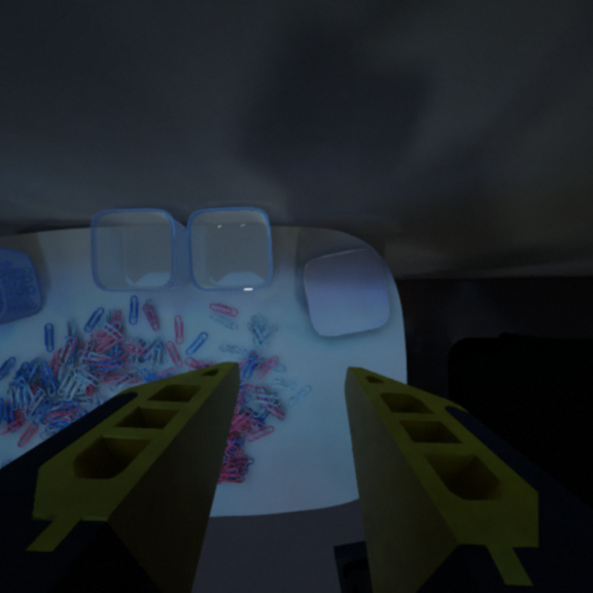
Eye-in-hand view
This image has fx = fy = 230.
For a two-finger grasp, how wide is the white plastic lid at [345, 288], in cm? Format: JSON
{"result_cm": 8.0}

What's the z-distance of the white plastic lid at [345, 288] from the camera, in cm? Format: JSON
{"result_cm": 23.1}

